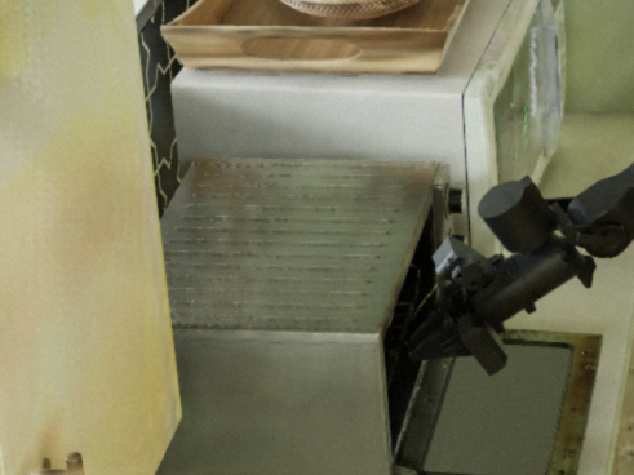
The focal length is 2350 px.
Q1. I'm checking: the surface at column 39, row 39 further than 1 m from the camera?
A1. yes

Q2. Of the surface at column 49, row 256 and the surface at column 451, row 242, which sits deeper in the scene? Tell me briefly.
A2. The surface at column 451, row 242, by depth.

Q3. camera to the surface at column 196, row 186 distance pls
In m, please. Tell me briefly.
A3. About 2.75 m from the camera.

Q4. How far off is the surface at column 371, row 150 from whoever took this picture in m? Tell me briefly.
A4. Looks like 2.87 m.

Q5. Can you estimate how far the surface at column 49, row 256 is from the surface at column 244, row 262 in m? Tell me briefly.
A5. Just about 0.99 m.

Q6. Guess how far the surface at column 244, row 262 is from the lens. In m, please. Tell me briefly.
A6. Depth: 2.56 m.

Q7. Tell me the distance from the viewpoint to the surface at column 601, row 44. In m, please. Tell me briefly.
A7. 3.43 m, roughly.

